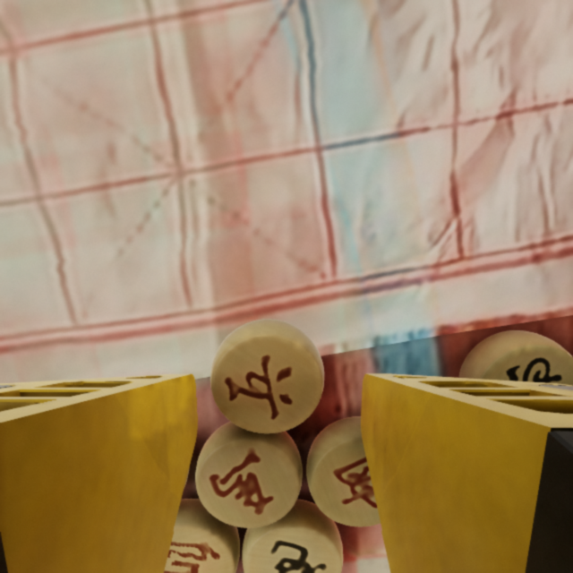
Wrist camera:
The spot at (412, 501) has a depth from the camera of 0.06 m.
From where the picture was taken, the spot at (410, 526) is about 0.06 m away.
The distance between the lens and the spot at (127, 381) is 0.07 m.
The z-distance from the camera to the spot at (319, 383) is 0.10 m.
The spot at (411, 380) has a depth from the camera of 0.07 m.
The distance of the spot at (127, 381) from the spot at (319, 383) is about 0.04 m.
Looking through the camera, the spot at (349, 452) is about 0.10 m away.
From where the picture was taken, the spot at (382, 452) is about 0.08 m away.
